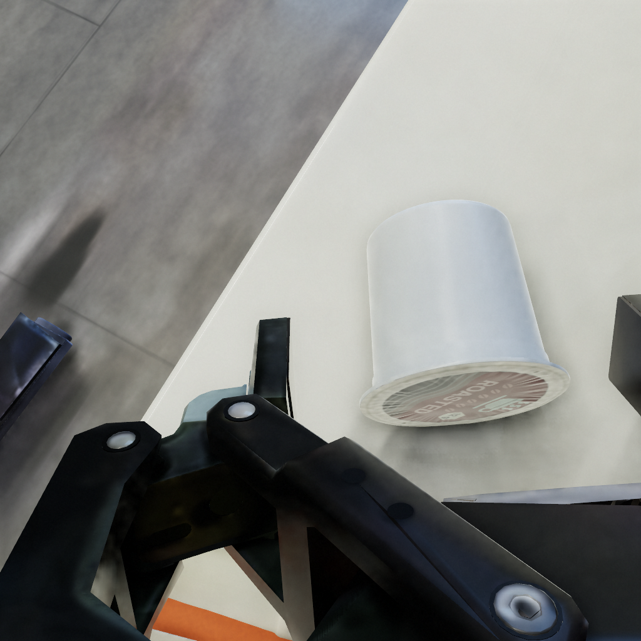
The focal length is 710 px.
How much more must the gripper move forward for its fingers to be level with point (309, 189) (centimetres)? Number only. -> 6.4
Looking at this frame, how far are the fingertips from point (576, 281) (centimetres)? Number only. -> 6.4
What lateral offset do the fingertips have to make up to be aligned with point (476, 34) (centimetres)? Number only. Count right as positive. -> 2.7
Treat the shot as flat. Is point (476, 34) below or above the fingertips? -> above
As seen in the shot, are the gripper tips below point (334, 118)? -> yes
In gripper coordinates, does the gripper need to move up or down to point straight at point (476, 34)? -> up
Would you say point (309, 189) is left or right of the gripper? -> left
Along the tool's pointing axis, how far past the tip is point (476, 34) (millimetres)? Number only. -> 98
